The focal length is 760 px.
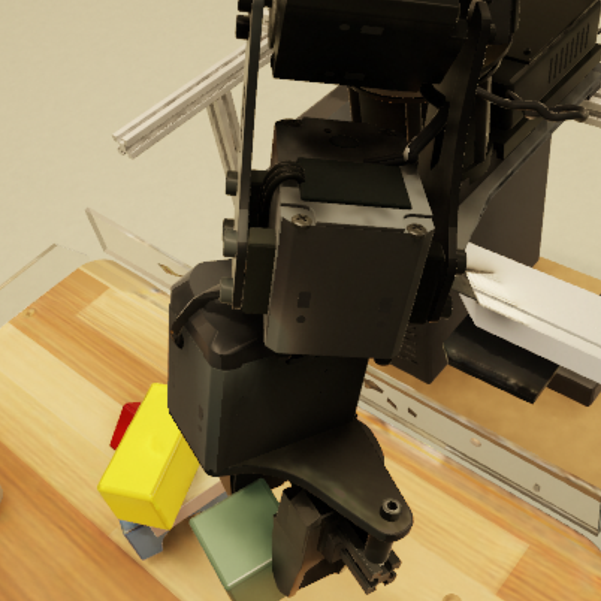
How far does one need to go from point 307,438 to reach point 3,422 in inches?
12.16

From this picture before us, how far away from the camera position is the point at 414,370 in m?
0.873

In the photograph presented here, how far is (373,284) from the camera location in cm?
15.1

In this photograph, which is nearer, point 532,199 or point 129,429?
point 129,429

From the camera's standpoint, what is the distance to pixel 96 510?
0.401 m

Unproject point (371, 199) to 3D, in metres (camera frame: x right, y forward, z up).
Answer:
(0.014, 0.149, 0.019)

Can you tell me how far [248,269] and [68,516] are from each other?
0.299 metres

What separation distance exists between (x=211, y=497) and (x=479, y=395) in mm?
556

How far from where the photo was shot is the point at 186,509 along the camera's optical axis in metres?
0.352

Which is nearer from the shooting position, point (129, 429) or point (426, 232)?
point (426, 232)

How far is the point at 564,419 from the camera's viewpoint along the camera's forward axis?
817 millimetres

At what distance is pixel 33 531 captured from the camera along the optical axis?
398 mm

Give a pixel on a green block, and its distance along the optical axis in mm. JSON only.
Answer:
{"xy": [248, 543], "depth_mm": 242}

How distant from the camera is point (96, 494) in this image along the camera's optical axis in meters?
0.408

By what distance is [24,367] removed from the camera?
19.04 inches

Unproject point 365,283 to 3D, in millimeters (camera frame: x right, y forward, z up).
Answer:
(13, 151, 3)

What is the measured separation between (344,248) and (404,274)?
0.54 inches

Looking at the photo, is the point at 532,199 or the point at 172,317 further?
the point at 532,199
